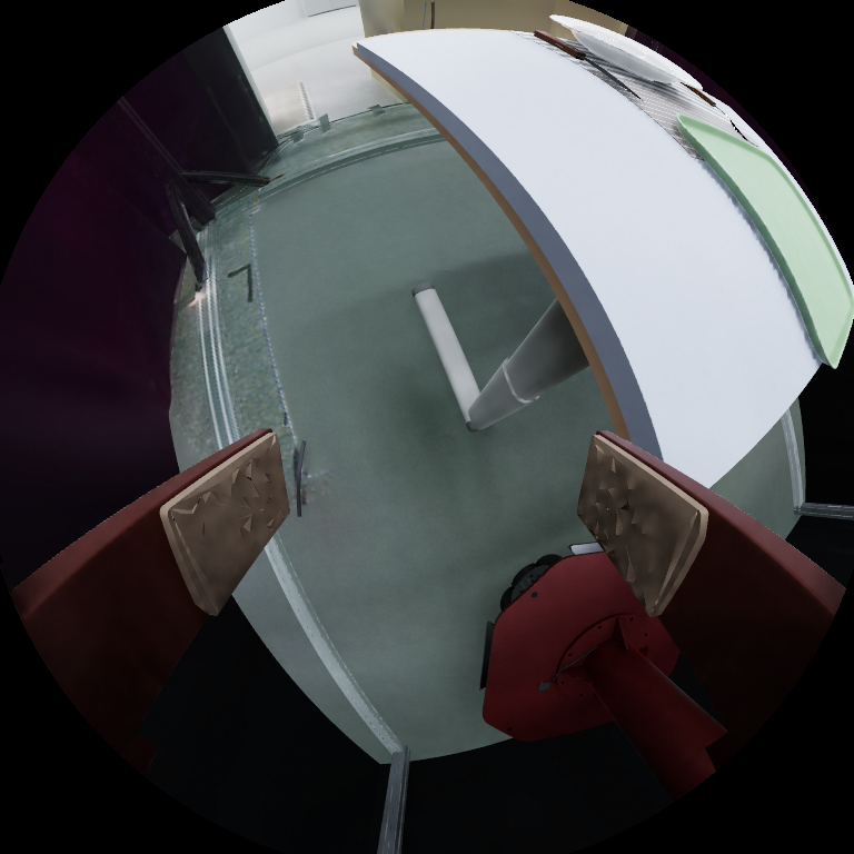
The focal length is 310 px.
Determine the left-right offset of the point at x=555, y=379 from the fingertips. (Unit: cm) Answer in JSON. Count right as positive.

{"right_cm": 11.0}

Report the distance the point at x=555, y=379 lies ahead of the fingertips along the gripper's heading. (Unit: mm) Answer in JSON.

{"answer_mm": 194}

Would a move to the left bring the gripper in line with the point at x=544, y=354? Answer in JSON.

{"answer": false}

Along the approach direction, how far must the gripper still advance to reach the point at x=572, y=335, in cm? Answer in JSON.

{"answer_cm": 13.6}

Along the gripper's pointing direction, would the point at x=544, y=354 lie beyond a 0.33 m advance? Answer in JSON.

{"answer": false}

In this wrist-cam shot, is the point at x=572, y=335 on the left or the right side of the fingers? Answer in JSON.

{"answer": "right"}

